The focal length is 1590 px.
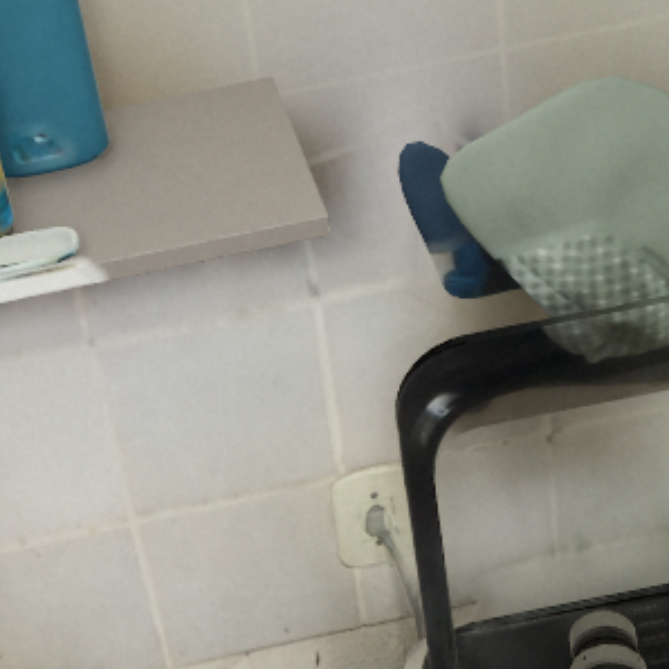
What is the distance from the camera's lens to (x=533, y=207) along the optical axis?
1.128m

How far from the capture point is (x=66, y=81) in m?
1.199

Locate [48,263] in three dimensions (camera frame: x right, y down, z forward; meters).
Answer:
(-0.202, -0.050, 1.117)

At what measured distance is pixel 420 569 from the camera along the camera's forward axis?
1.256 meters

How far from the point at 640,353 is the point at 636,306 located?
0.037 m

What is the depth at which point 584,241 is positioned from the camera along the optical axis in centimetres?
115.1

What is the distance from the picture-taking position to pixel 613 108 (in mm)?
1107

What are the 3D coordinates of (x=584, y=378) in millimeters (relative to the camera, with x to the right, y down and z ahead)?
(187, 32, 1201)

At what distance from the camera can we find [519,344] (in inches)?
46.41

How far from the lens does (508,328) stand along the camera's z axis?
1.182 metres

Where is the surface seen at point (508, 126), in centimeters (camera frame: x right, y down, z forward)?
(12.0, -14.3, 110.1)

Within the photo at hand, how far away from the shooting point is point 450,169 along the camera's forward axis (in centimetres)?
111.0

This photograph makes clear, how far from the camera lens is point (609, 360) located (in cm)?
119.7
